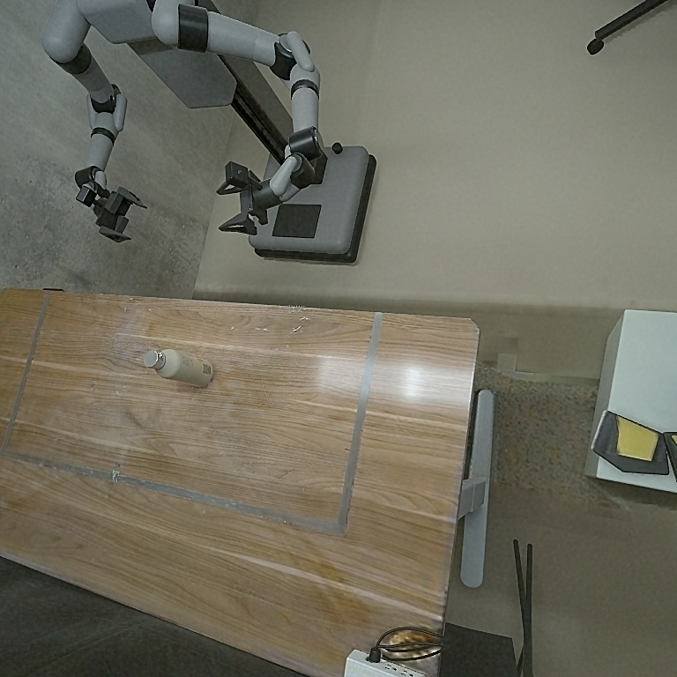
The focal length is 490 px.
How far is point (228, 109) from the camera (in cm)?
251.6
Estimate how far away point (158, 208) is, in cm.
212.8
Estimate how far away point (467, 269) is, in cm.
192.0
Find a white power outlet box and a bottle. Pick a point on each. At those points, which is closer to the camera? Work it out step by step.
White power outlet box: pixel (368, 665), depth ≈ 86.2 cm
Bottle: pixel (176, 362), depth ≈ 105.6 cm
Depths: 86.2 < 105.6
Closer to the camera: white power outlet box
